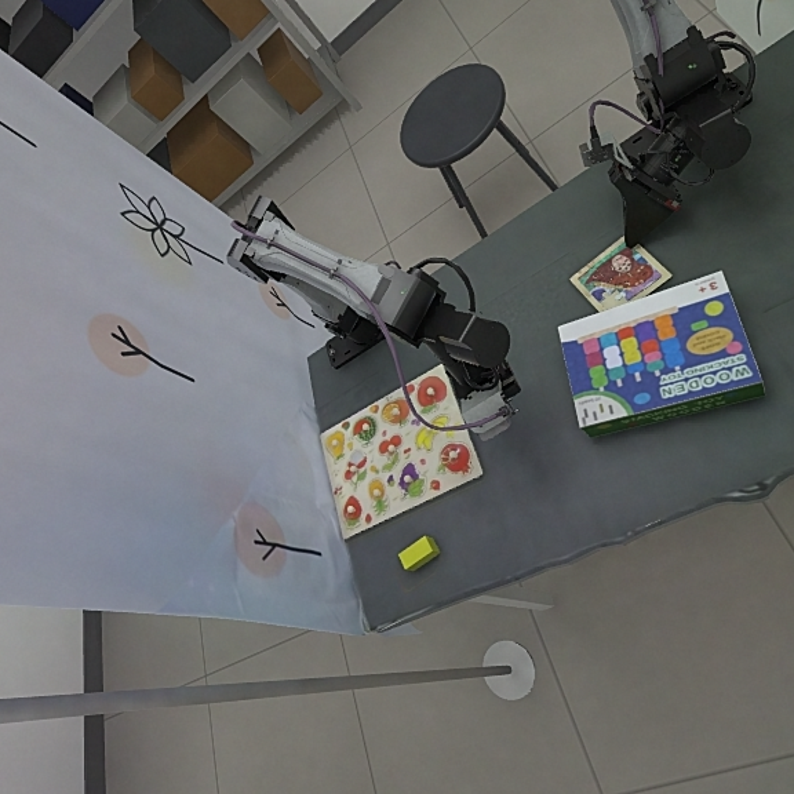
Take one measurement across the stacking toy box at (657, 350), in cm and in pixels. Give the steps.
True size ~ 17.5 cm
Edge pixels: (645, 296), (674, 417)
Size in pixels = sqrt((674 - 645)**2 + (417 - 296)**2) = 124 px
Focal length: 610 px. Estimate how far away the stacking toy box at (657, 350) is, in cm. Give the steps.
Depth = focal length * true size / size in pixels = 610 * 17.5 / 124 = 86.1 cm
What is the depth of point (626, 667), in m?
1.42
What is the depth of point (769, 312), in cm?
81.3
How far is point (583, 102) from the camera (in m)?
1.99
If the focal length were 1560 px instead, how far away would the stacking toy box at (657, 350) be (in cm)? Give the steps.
Depth = focal length * true size / size in pixels = 1560 * 17.5 / 124 = 220.2 cm
